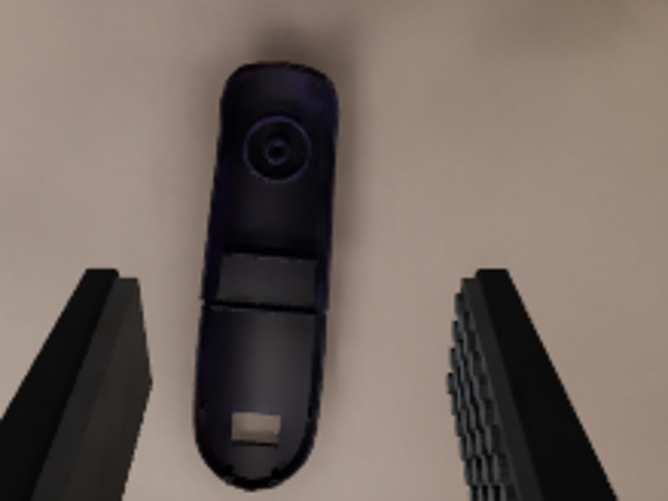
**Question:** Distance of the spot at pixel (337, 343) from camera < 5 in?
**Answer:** no

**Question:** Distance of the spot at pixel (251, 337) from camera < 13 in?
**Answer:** yes

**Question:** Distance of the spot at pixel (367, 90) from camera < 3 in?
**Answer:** no

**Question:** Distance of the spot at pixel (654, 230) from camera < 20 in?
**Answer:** yes

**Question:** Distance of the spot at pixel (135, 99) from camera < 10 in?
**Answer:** yes

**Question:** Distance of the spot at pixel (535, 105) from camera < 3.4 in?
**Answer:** no

